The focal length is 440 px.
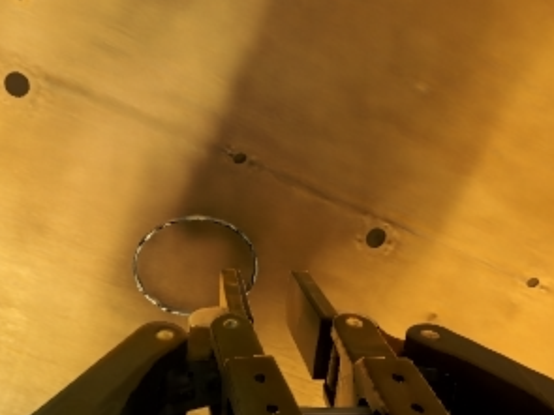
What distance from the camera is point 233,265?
0.190m

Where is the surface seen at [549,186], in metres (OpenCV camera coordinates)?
(0.112, -0.009, 0.211)

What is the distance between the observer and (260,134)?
17.7 centimetres

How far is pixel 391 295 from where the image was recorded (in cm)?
21.0

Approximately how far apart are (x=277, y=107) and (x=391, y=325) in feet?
0.374

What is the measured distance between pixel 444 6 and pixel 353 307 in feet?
0.417

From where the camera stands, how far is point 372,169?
0.191m

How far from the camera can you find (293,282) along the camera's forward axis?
6.39 inches

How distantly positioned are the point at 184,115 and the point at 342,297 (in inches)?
4.21

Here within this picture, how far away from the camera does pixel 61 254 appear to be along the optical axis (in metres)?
0.172

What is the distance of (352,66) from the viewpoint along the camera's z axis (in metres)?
0.178

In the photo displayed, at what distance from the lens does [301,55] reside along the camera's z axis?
17.2 cm

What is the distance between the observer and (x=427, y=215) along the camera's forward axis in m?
0.202

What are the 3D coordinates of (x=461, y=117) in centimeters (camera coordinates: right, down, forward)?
(7.1, -3.7, 19.3)

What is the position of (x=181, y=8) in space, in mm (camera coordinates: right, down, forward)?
(-37, -74, 158)
